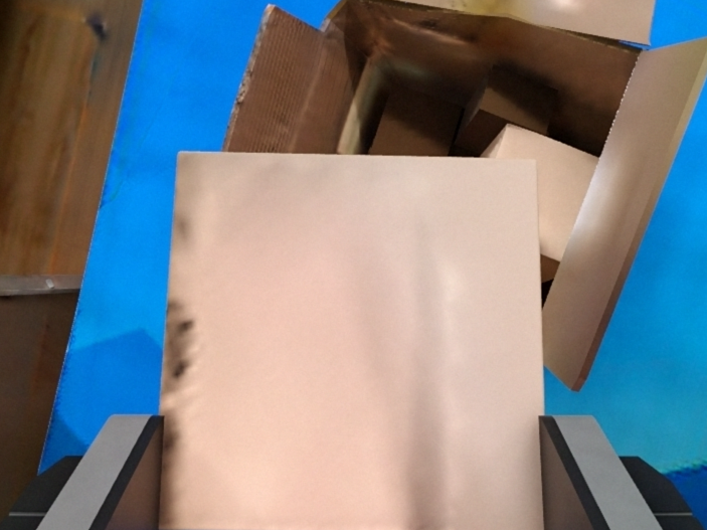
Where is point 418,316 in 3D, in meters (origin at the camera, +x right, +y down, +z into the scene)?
(0.008, 0.007, 0.091)

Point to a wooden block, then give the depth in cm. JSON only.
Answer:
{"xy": [281, 376], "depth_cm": 9.0}

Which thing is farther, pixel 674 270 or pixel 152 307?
pixel 152 307

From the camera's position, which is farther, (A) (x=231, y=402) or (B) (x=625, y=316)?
(B) (x=625, y=316)

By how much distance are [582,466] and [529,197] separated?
0.035m

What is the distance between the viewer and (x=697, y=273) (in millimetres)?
349

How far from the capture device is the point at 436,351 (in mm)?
90

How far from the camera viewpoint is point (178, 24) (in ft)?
1.548

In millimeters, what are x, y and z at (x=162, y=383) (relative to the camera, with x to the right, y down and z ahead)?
(-24, 15, 90)

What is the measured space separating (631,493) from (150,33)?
0.476 meters

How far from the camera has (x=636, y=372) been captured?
36.0 cm

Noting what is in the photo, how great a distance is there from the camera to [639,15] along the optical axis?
24.1 cm

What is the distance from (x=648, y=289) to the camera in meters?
0.358

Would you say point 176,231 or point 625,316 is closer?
point 176,231

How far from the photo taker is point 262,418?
0.089 metres

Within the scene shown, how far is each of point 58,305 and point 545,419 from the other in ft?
3.642

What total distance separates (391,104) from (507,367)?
0.266 m

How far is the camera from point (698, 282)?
349 mm
